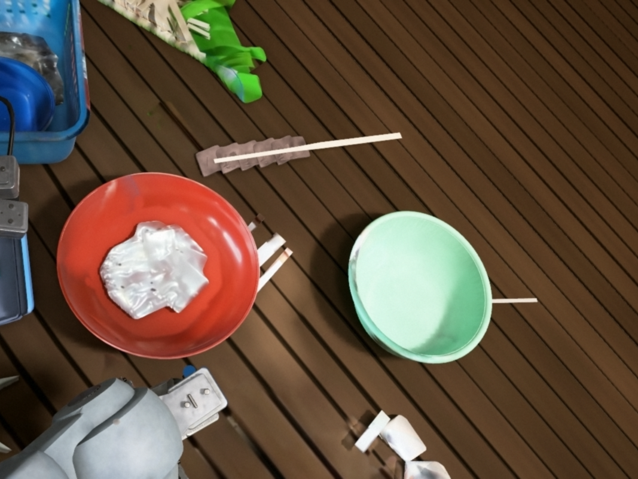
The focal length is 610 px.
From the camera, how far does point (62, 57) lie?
1.050 metres

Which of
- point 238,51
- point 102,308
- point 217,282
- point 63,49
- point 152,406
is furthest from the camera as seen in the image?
point 238,51

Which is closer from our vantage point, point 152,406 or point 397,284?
point 152,406

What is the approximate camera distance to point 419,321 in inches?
43.41

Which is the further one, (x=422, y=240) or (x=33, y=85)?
(x=422, y=240)

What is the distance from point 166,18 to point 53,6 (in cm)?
20.4

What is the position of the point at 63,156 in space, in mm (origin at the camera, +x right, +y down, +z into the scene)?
(-408, -132, 959)

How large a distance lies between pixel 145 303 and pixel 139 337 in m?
0.053

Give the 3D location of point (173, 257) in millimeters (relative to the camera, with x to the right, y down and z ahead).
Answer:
(-231, 28, 954)

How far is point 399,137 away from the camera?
1.265 metres

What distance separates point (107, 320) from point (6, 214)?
0.232m

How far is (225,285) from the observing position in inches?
38.42

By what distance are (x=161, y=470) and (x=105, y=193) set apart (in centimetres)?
57.1

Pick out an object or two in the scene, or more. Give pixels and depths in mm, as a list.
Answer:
- green bag (231,68): 1159 mm
- grey-brown layered strip (283,151): 1137 mm
- mint-green basin (409,267): 1142 mm

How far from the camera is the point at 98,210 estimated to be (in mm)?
913

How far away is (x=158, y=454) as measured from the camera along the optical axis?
0.430m

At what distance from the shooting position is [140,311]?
3.001 feet

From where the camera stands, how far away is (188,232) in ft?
3.276
